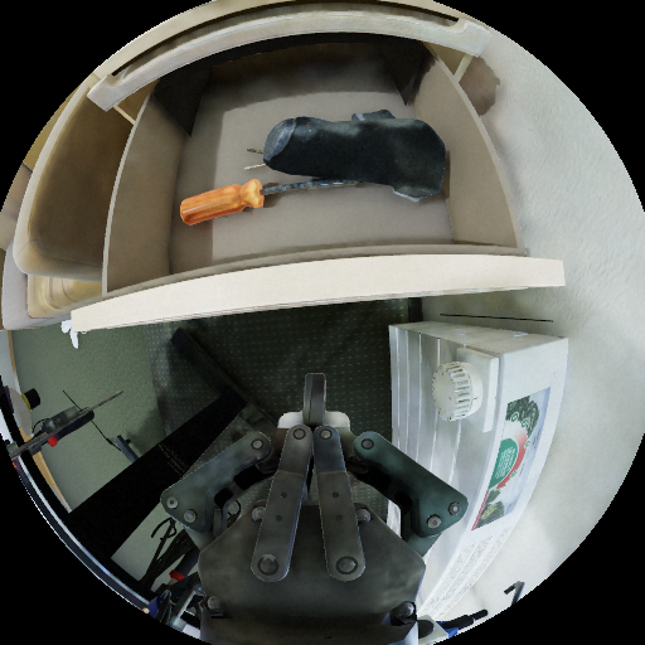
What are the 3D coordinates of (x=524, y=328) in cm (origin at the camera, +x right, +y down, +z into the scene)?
(28.4, 0.8, 24.4)

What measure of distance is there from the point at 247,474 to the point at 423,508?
0.271 feet

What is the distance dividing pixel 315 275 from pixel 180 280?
91 mm

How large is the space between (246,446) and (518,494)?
353mm

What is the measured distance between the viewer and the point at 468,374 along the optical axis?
0.189 meters

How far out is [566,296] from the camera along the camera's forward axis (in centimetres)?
16.3

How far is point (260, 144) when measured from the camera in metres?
0.212

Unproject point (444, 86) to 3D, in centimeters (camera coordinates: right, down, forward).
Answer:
(12.1, -23.4, 12.4)

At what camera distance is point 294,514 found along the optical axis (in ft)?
0.201

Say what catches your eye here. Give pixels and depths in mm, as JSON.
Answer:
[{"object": "orange screwdriver", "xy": [199, 211], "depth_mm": 192}]

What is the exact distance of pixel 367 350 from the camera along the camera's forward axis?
764mm

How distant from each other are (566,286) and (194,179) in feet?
1.495

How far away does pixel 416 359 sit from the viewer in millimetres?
407

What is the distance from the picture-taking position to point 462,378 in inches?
7.35

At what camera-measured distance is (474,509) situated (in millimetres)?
174

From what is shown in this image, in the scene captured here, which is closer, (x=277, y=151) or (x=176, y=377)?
(x=277, y=151)

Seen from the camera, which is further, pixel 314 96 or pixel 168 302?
pixel 314 96

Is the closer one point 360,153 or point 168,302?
point 168,302
